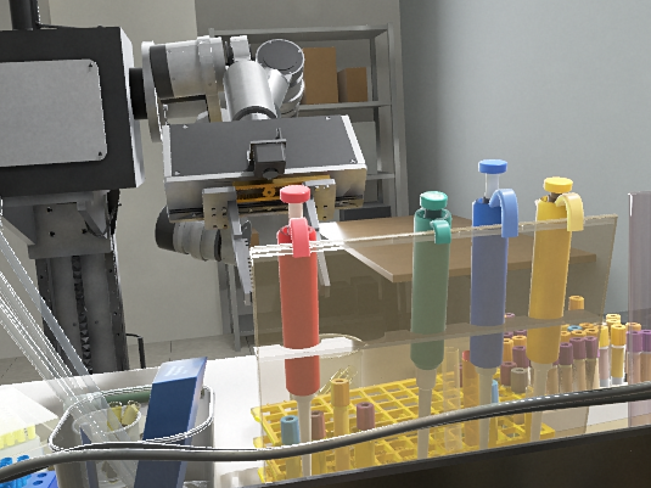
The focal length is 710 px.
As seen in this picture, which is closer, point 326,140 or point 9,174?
point 326,140

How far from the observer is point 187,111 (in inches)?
43.04

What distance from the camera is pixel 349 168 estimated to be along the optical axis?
22.40 inches

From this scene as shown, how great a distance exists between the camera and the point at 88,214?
1084 millimetres

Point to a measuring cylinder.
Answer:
(643, 263)

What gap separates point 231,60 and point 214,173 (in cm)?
19.5

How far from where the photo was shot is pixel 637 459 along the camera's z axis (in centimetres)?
46.8

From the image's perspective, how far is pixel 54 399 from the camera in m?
0.898

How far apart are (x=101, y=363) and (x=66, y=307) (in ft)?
0.413

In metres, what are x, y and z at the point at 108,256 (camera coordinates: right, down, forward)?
(-0.394, 0.022, 1.290)

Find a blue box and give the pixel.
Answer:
(177,392)

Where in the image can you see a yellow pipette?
[562,209]

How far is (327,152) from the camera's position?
1.911 feet

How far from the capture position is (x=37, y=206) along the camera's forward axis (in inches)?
48.33

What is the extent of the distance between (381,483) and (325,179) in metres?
0.238

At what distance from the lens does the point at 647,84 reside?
2129 millimetres

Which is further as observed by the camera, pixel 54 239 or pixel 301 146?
pixel 54 239

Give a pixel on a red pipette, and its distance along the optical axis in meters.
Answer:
(293, 197), 0.443 meters

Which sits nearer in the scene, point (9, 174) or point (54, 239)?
point (9, 174)

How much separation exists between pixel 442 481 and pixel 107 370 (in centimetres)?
103.9

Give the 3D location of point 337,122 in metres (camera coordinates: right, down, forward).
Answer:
(0.010, -0.106, 0.615)
